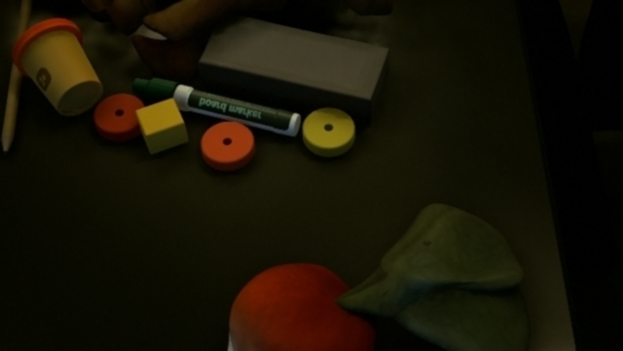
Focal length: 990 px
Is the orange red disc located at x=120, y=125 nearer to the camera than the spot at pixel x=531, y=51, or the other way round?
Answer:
the orange red disc located at x=120, y=125
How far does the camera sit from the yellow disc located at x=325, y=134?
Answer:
around 67.7 centimeters
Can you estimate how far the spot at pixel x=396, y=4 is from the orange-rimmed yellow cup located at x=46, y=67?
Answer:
around 26.7 centimeters
